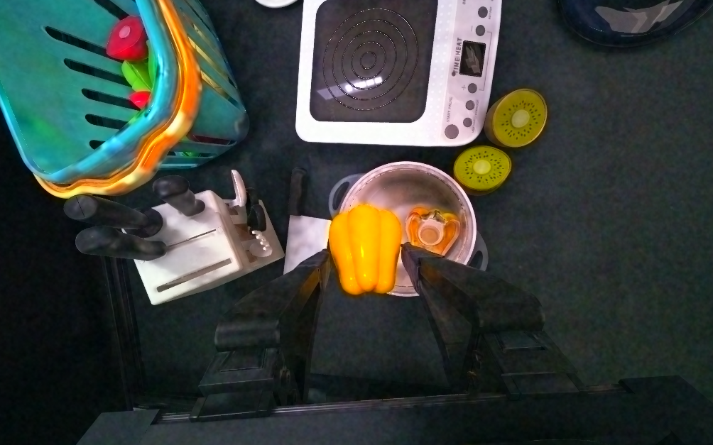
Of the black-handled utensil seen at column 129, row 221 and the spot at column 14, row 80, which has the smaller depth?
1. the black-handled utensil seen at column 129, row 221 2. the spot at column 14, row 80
1
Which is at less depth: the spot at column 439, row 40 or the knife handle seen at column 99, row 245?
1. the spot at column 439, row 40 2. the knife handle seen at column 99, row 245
2
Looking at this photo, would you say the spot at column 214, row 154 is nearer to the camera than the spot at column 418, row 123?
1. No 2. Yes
1
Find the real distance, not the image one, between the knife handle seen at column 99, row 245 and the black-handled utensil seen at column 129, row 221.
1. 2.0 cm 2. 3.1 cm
2
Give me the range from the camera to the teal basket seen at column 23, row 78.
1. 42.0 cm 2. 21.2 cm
2
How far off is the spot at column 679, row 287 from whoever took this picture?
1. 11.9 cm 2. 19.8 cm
2
